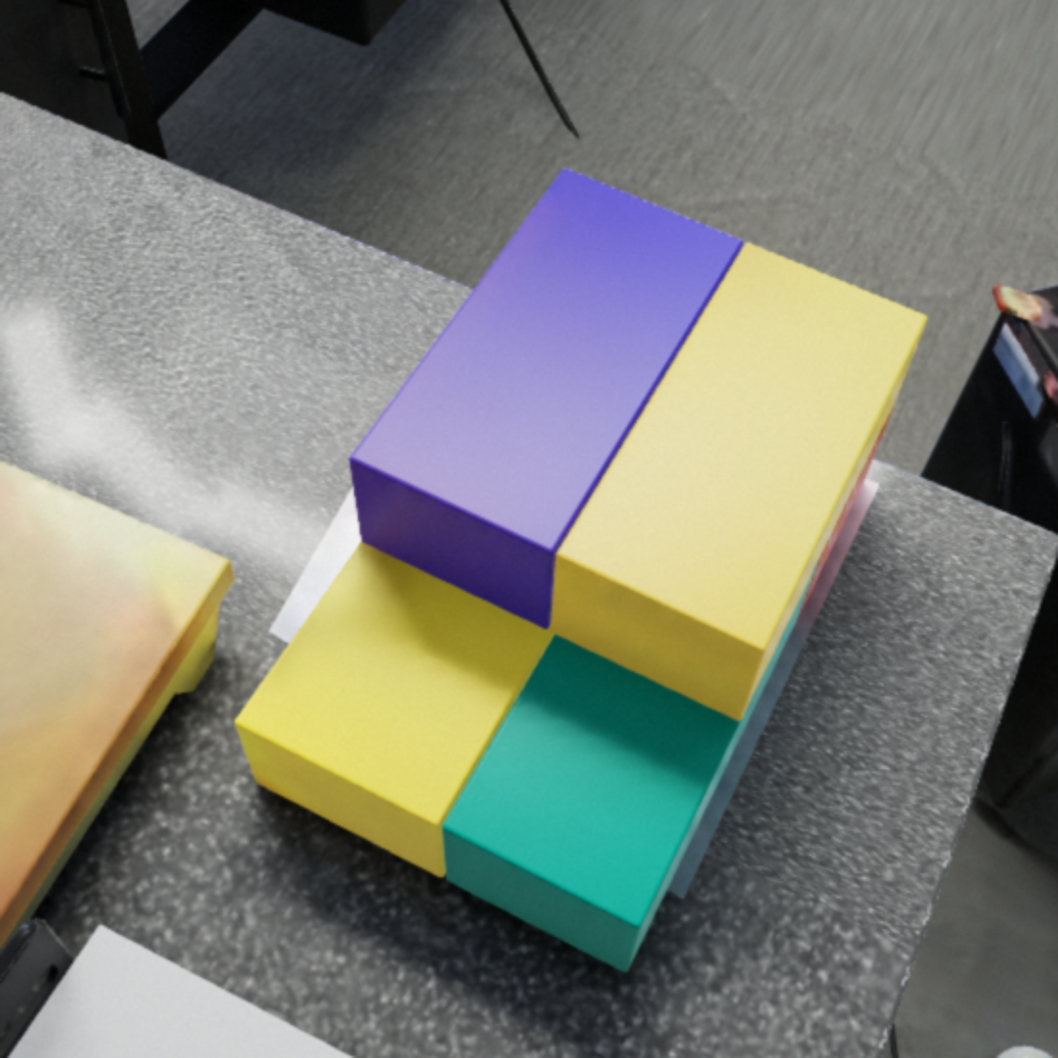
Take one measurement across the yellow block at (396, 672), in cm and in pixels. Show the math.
True size ≈ 11.5 cm
Endpoints: (329, 820), (439, 579)
Apparent size = √((439 - 329)² + (820 - 579)²) = 265 px
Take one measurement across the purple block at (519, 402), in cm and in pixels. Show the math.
True size ≈ 20.0 cm
Endpoints: (432, 574), (626, 194)
Apparent size = √((626 - 432)² + (574 - 194)²) = 427 px
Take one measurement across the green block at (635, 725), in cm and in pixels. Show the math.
True size ≈ 9.0 cm
Endpoints: (531, 673), (725, 770)
Apparent size = √((725 - 531)² + (770 - 673)²) = 217 px
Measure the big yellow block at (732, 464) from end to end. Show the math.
True size ≈ 20.0 cm
Endpoints: (632, 671), (825, 274)
Apparent size = √((825 - 632)² + (671 - 274)²) = 441 px
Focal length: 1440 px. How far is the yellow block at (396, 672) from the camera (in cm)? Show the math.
Depth = focal length × true size / apparent size = 1440 × 11.5 / 265 = 62.5 cm
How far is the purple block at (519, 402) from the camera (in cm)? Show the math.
Depth = focal length × true size / apparent size = 1440 × 20.0 / 427 = 67.4 cm
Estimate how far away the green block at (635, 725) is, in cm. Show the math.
Depth = focal length × true size / apparent size = 1440 × 9.0 / 217 = 59.7 cm
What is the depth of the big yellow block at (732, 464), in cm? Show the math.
Depth = focal length × true size / apparent size = 1440 × 20.0 / 441 = 65.3 cm
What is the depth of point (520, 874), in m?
0.566
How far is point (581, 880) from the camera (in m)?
0.560
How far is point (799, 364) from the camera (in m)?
0.621
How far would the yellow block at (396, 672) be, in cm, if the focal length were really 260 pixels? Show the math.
Depth = focal length × true size / apparent size = 260 × 11.5 / 265 = 11.3 cm
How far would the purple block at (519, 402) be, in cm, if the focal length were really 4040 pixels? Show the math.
Depth = focal length × true size / apparent size = 4040 × 20.0 / 427 = 189.2 cm
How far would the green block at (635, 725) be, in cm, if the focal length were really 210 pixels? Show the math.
Depth = focal length × true size / apparent size = 210 × 9.0 / 217 = 8.7 cm
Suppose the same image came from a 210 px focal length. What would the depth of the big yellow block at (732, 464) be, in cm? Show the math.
Depth = focal length × true size / apparent size = 210 × 20.0 / 441 = 9.5 cm
